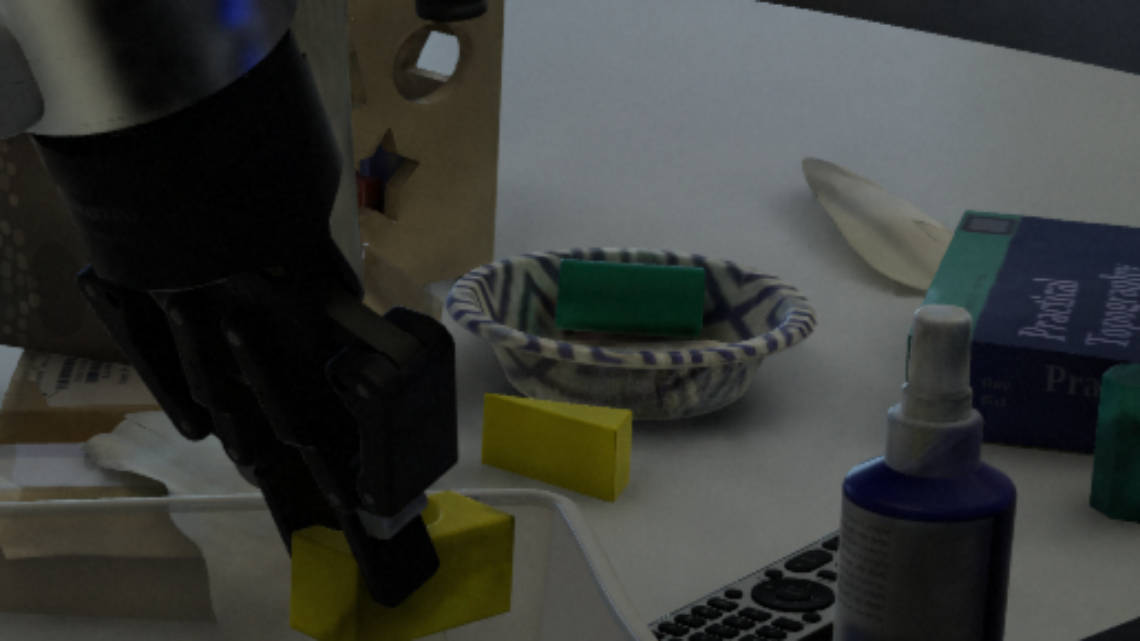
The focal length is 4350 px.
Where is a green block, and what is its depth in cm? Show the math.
Location: (630, 288)
Edge pixels: (557, 294), (704, 303)
Size in pixels = √((704 - 557)² + (303 - 294)²) = 147 px
Physical size ≈ 6.1 cm
Distance from the camera = focal length × physical size / size in pixels = 4350 × 6.1 / 147 = 180.5 cm
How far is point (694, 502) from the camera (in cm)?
166.8
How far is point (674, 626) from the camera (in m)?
1.492
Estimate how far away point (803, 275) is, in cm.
195.2
